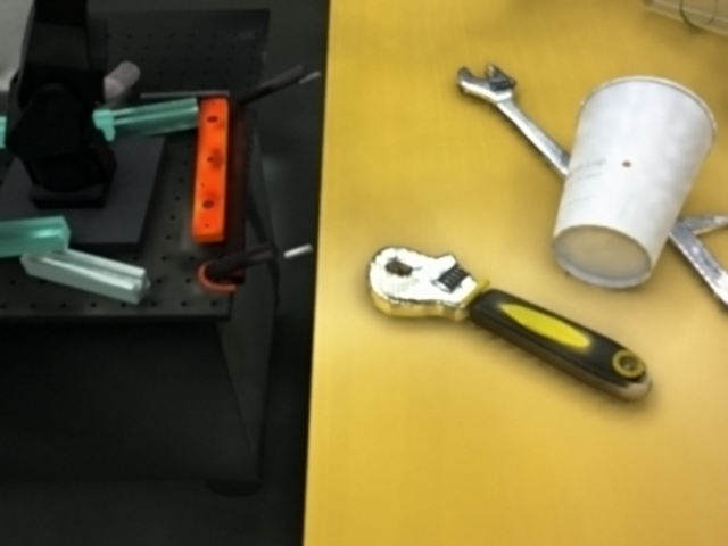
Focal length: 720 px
Which is at a greater distance from the camera, the yellow black handled wrench located at (514, 323) or the silver wrench located at (505, 85)? Answer in a sentence.

The more distant is the silver wrench.

How far away does the white paper cup located at (638, 163) sit from the point where this was shot? Answer in a sentence.

The camera is 411 mm from the white paper cup located at (638, 163).

What's the as-the-crow-flies distance from the yellow black handled wrench located at (514, 323) to the spot at pixel (675, 286)? Answer in a sentence.

That's roughly 115 mm.

In this picture, how far from the camera is the spot at pixel (562, 489)? Tell me briefly.

About 360 mm from the camera.

Depth estimate for the spot at pixel (536, 502), please. Tell me briefly.

Roughly 356 mm from the viewpoint.

